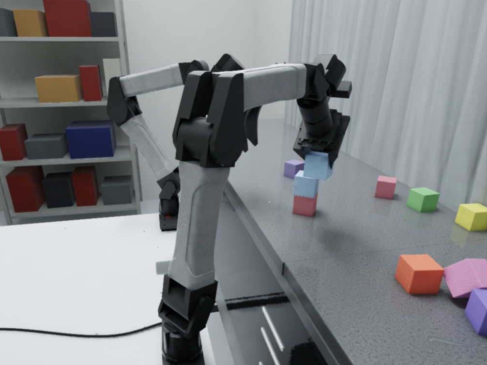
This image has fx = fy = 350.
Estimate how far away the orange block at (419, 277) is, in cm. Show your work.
Real size ≈ 7.5 cm
Edges: (419, 254), (420, 293)
Apparent size = √((420 - 419)² + (293 - 254)²) = 39 px
Depth = focal length × real size / apparent size = 350 × 7.5 / 39 = 67.3 cm
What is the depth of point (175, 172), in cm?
111.4
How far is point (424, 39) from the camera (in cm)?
106.9
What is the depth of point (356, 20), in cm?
141.7
